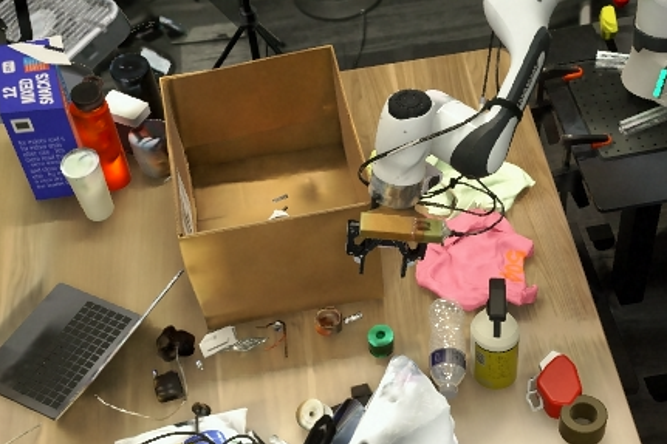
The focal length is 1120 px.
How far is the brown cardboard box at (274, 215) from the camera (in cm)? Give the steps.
Actual size: about 53.2 cm
Edge pixels: (246, 62), (292, 313)
Apparent size = sqrt((292 - 246)^2 + (313 - 62)^2) = 255 px
Depth = focal length * actual size / apparent size = 1120 * 53.2 / 255 = 233.7 cm
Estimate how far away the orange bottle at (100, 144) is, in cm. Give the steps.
Actual size: about 25.2 cm
Edge pixels: (82, 81), (114, 190)
Apparent size = sqrt((114 - 82)^2 + (190 - 81)^2) = 114 px
Depth = focal length * actual size / apparent size = 1120 * 25.2 / 114 = 247.6 cm
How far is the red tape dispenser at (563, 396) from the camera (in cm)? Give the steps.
Actual size: about 15.5 cm
Edge pixels: (540, 373), (603, 436)
Apparent size = sqrt((603 - 540)^2 + (436 - 373)^2) = 89 px
Depth = focal length * actual size / apparent size = 1120 * 15.5 / 89 = 195.1 cm
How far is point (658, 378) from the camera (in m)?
2.736
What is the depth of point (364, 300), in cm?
218.4
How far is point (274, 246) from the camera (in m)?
2.016
